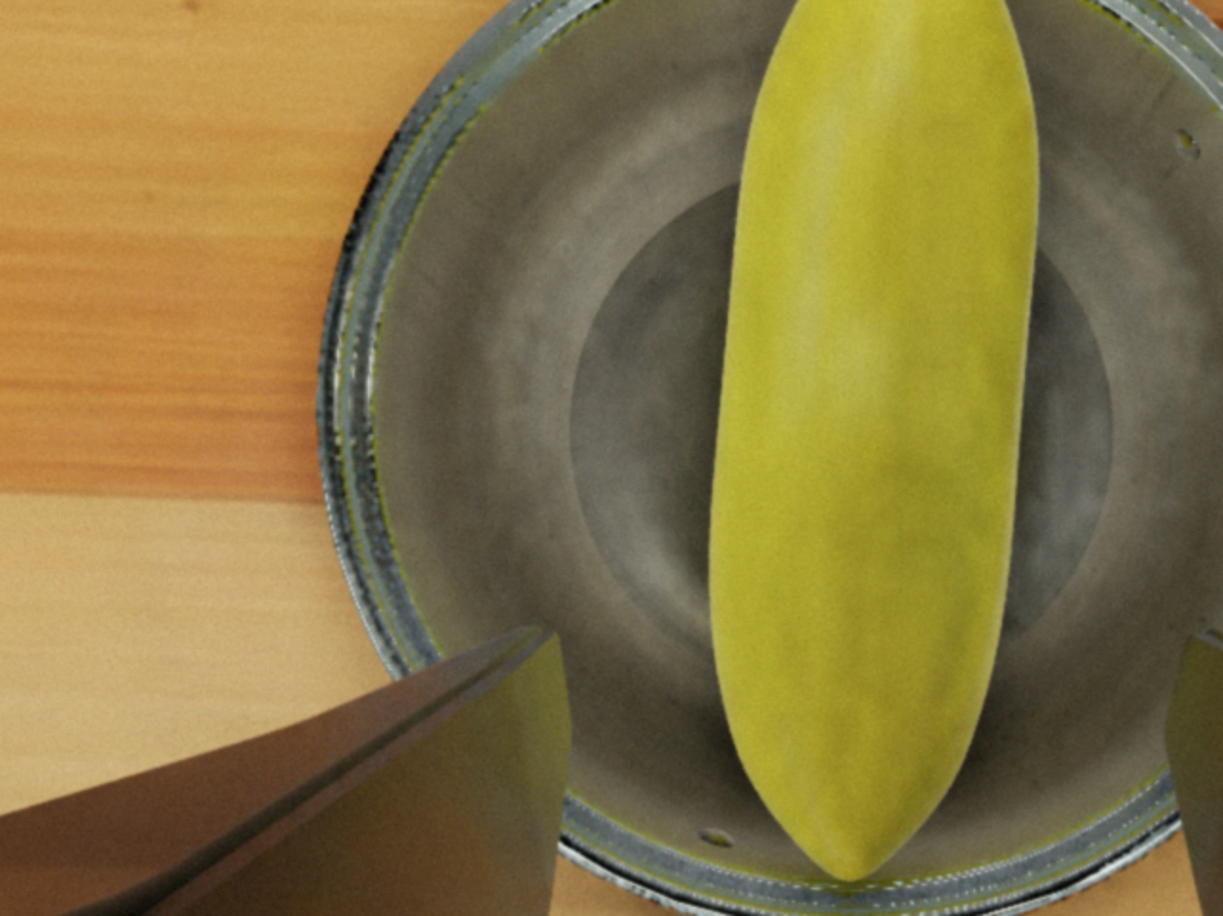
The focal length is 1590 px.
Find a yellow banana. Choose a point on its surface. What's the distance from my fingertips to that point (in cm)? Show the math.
Where the fingertips would meet: pixel (870, 677), depth ≈ 11.2 cm
Yellow banana: pixel (862, 505), depth ≈ 14.7 cm
Ahead = object depth - fingertip depth = 14.7 - 11.2 = 3.5 cm
Right of the fingertips ≈ 0.1 cm
Down from the fingertips ≈ -0.9 cm
Straight-line distance = sqrt(ahead^2 + right^2 + down^2) = sqrt(3.5^2 + 0.1^2 + (-0.9)^2) = 3.6 cm
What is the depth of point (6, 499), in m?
0.18
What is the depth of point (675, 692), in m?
0.17
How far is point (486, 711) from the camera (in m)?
0.09
